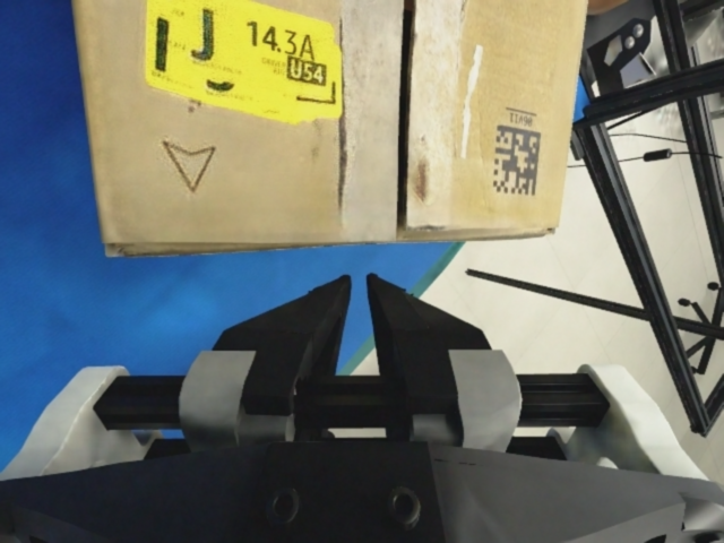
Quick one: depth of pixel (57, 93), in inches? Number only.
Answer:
6.7
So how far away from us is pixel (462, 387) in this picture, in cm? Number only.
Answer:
7.4
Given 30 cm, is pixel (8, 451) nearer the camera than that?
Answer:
Yes
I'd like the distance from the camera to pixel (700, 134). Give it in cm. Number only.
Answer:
41.0
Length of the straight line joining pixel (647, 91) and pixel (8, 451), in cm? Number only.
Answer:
50.7
